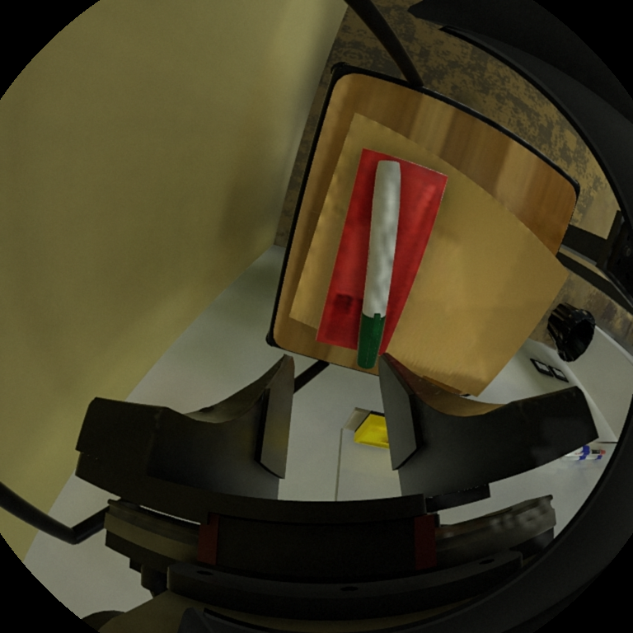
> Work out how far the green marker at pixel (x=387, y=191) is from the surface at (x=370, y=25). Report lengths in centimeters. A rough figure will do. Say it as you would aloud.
Thirteen centimetres.
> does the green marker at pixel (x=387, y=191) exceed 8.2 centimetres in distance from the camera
Yep.
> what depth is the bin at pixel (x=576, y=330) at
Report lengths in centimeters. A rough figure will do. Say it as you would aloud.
Eighty-eight centimetres.
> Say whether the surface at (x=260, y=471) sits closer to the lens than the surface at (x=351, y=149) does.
Yep.
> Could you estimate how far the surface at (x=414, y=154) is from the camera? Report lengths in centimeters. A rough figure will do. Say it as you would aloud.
Fifteen centimetres.
